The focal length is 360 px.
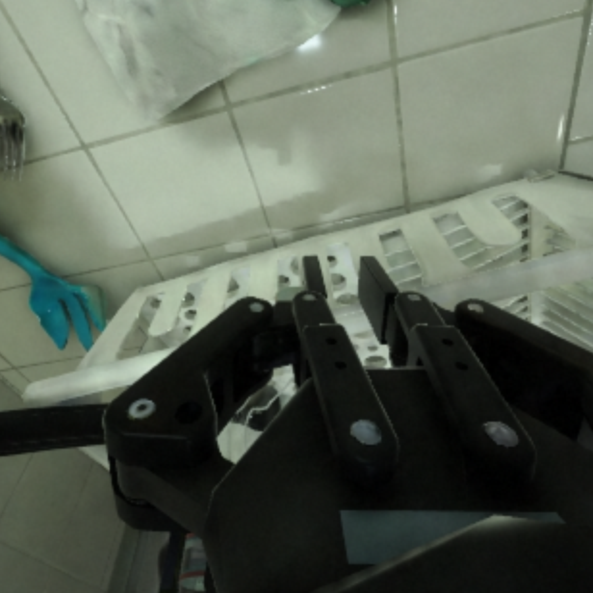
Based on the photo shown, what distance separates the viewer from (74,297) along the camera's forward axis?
33.6 cm

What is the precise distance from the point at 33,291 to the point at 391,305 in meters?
0.328

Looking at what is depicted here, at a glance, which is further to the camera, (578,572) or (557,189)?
(557,189)

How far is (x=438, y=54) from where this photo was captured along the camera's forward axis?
194mm

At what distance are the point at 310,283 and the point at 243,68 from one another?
0.152 meters

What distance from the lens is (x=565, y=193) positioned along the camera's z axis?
0.767ft

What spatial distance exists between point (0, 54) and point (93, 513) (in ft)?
1.965

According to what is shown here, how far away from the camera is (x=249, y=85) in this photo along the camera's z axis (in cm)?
20.1

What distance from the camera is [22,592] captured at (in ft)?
1.563

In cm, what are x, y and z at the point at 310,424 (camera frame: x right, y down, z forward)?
(0.2, 2.3, 8.8)

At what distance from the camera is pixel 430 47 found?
7.48 inches

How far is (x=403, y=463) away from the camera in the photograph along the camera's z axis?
0.081 m

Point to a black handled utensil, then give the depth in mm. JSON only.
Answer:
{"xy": [41, 430], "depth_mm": 242}

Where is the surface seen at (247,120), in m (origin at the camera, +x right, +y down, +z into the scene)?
(-0.036, -0.126, 0.219)

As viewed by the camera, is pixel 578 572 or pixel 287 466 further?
pixel 287 466

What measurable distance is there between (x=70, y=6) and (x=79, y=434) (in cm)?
26.8

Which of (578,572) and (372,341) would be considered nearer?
(578,572)

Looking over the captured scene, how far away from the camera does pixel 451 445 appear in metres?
0.086
